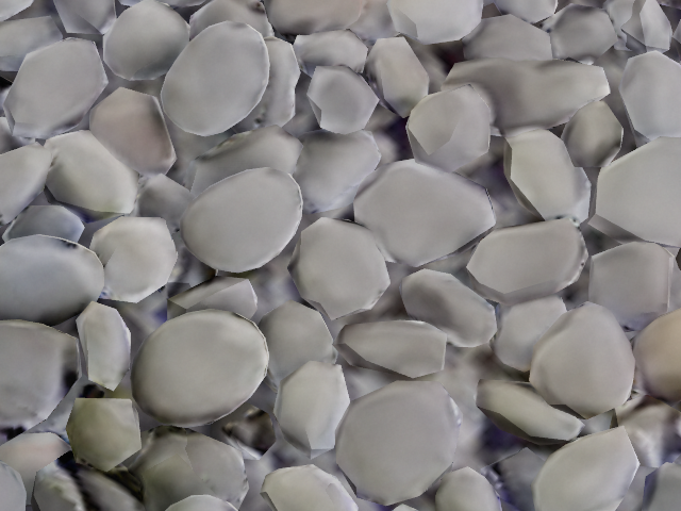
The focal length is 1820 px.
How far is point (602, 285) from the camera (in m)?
0.521
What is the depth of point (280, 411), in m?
0.490
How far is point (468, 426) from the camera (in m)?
0.506
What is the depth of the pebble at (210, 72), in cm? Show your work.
Real span: about 2.7 cm
Edges: (182, 50), (254, 107)
Span in the image = sqrt((254 - 182)^2 + (107 - 50)^2) = 92 px
Distance = focal length * real span / span in the image = 1820 * 2.7 / 92 = 53.4 cm
